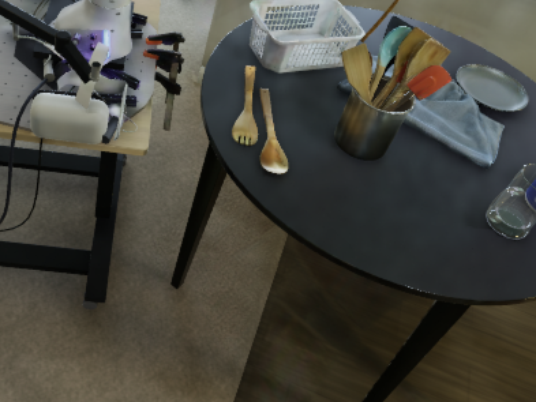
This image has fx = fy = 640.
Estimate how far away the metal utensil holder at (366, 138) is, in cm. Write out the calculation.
Physical span ≈ 12.9 cm
Edge pixels: (343, 109), (396, 132)
Apparent span = √((396 - 343)² + (132 - 109)²) = 58 px
Depth = focal length · physical span / apparent span = 640 · 12.9 / 58 = 142.3 cm
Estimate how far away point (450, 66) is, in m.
1.861
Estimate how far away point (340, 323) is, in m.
2.072
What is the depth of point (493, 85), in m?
1.818
